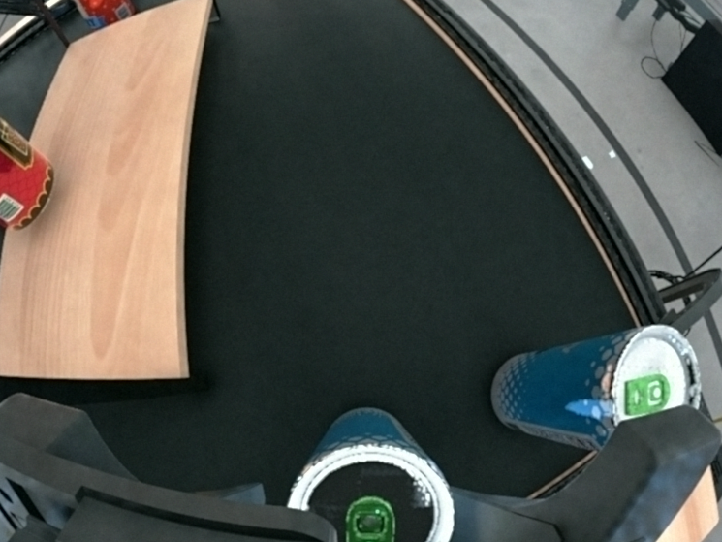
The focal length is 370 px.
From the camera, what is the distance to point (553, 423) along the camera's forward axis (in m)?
0.143

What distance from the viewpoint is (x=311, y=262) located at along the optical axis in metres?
0.258

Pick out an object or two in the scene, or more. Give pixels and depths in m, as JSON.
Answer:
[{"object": "wooden shelf", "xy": [78, 331], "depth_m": 0.200}]

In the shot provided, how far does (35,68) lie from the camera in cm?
35.2

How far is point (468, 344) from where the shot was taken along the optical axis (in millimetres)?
241

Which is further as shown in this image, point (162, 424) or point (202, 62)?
point (202, 62)

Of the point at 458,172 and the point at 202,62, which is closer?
the point at 458,172

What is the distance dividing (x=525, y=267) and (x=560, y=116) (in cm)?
144.1

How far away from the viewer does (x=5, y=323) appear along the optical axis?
0.201 m

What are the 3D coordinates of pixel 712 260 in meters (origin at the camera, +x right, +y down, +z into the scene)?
(1.585, -0.044, 1.137)

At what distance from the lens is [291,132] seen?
0.955 feet

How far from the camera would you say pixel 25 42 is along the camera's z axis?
0.378 meters

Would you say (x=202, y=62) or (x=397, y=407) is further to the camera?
(x=202, y=62)

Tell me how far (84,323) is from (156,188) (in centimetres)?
10.7

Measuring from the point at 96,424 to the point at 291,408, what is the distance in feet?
0.539

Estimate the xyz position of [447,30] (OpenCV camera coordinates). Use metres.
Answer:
(0.092, -0.254, 0.328)

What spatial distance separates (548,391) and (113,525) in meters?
0.168

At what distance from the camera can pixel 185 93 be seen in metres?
0.255
